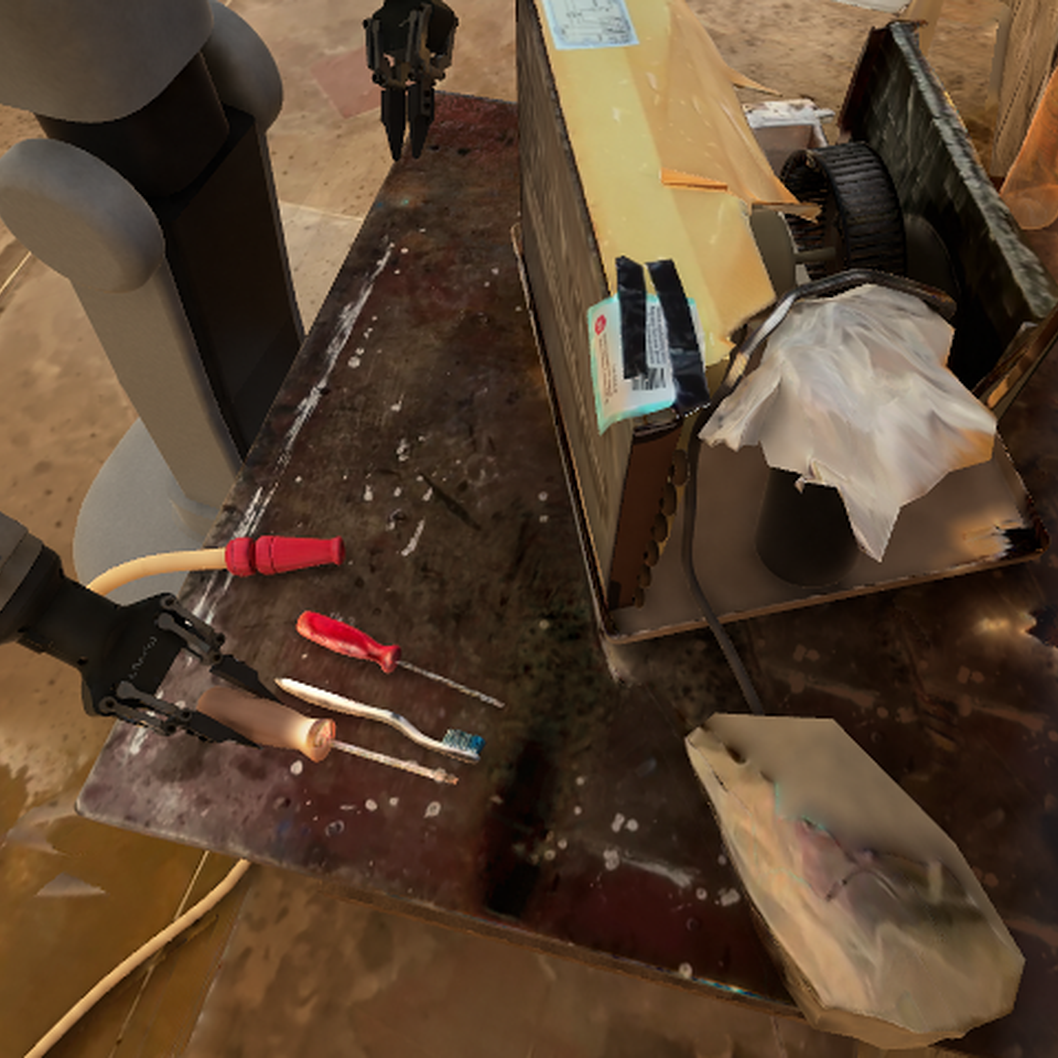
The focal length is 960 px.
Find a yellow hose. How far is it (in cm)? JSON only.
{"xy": [225, 884], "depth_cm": 141.1}
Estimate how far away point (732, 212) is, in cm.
60.4
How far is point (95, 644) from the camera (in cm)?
62.8
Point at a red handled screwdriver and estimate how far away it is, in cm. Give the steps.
Position in the image: (329, 638)
Edge pixels: (299, 619), (499, 707)
Apparent span = sqrt((499 - 299)^2 + (707 - 619)^2) = 219 px
Actual span: about 18.2 cm
Distance from the camera = focal length * actual span / apparent span = 960 * 18.2 / 219 = 79.8 cm
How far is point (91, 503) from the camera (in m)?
1.457
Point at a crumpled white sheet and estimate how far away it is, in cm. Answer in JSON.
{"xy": [858, 413], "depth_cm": 55.7}
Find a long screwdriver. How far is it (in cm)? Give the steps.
Position in the image: (236, 715)
Edge pixels: (198, 701), (456, 781)
Apparent span = sqrt((456 - 198)^2 + (781 - 701)^2) = 270 px
Actual span: about 20.0 cm
Distance from the camera = focal length * actual span / apparent span = 960 * 20.0 / 270 = 71.1 cm
